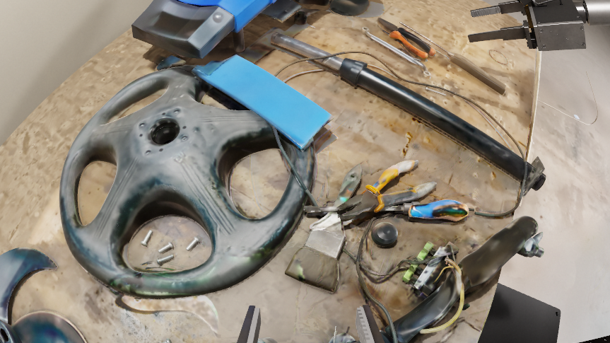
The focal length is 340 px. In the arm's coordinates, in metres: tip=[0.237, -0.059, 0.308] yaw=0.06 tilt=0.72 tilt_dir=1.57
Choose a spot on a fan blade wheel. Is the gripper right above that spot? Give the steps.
Fan blade wheel: pixel (61, 339)
Spot straight below the gripper: (294, 341)
Offset right in the image ≈ -0.322 m
Offset up in the image ≈ -0.030 m
Image right, in the arm's axes = (cos(yaw), sin(yaw)) = (cos(0.06), sin(0.06)) = (0.998, 0.060)
Image up, in the arm's axes = (-sin(yaw), cos(yaw)) = (-0.060, 0.998)
Move = offset right × image right + offset up × image up = -0.322 × (0.998, 0.060) + (-0.030) × (-0.060, 0.998) = (-0.320, -0.049) m
Goal = tip + move = (0.237, -0.059) + (-0.320, -0.049) = (-0.083, -0.108) m
Distance to move = √((-0.320)² + (-0.049)²) = 0.324 m
Lined up (within 0.02 m)? 0.324 ≥ 0.02, so no
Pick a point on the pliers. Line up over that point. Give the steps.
Pliers: pixel (372, 203)
Spot straight below the gripper: (294, 341)
Offset right in the image ≈ 0.103 m
Offset up in the image ≈ 0.178 m
Image right, in the arm's axes = (cos(yaw), sin(yaw)) = (cos(0.06), sin(0.06)) = (0.998, 0.060)
Image up, in the arm's axes = (-sin(yaw), cos(yaw)) = (-0.060, 0.998)
Move = offset right × image right + offset up × image up = 0.103 × (0.998, 0.060) + 0.178 × (-0.060, 0.998) = (0.092, 0.184) m
Goal = tip + move = (0.237, -0.059) + (0.092, 0.184) = (0.329, 0.125) m
Distance to move = √(0.092² + 0.184²) = 0.206 m
Lined up before the move (within 0.02 m)? 0.206 ≥ 0.02, so no
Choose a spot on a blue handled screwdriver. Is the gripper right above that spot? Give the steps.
Blue handled screwdriver: pixel (440, 209)
Spot straight below the gripper: (294, 341)
Offset right in the image ≈ 0.205 m
Offset up in the image ≈ 0.171 m
Image right, in the arm's axes = (cos(yaw), sin(yaw)) = (cos(0.06), sin(0.06)) = (0.998, 0.060)
Image up, in the arm's axes = (-sin(yaw), cos(yaw)) = (-0.060, 0.998)
Move = offset right × image right + offset up × image up = 0.205 × (0.998, 0.060) + 0.171 × (-0.060, 0.998) = (0.194, 0.183) m
Goal = tip + move = (0.237, -0.059) + (0.194, 0.183) = (0.431, 0.124) m
Distance to move = √(0.194² + 0.183²) = 0.267 m
Lined up (within 0.02 m)? 0.267 ≥ 0.02, so no
